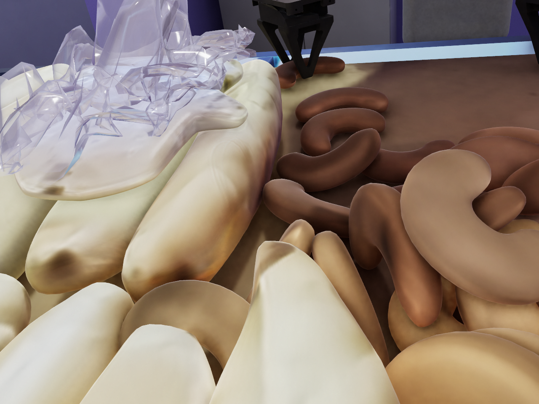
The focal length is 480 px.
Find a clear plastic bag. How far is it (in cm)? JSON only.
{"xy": [45, 132], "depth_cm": 30.2}
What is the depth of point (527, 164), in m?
0.272
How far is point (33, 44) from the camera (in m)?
1.561
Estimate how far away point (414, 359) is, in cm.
19.1
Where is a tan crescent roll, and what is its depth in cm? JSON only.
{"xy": [473, 255], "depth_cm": 20.3}
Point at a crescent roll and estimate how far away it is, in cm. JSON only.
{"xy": [359, 158], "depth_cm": 37.0}
